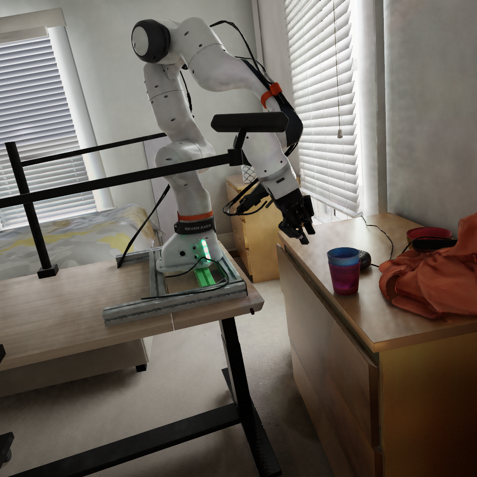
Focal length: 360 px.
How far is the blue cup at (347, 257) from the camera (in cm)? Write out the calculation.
True size ≈ 7.3 cm
Endpoints: (327, 257), (359, 257)
Size in the image = 359 - 327 = 32 px
Distance from the camera = focal length · true size / size in the image = 360 · 7.3 / 32 = 82.1 cm
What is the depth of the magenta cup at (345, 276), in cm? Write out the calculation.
True size ≈ 6.5 cm
Endpoints: (331, 278), (359, 276)
Size in the image = √((359 - 331)² + (278 - 276)²) = 28 px
Distance from the camera = focal length · true size / size in the image = 360 · 6.5 / 28 = 83.6 cm
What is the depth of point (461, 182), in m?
1.088
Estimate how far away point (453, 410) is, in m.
0.774
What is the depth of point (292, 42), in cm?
218.2
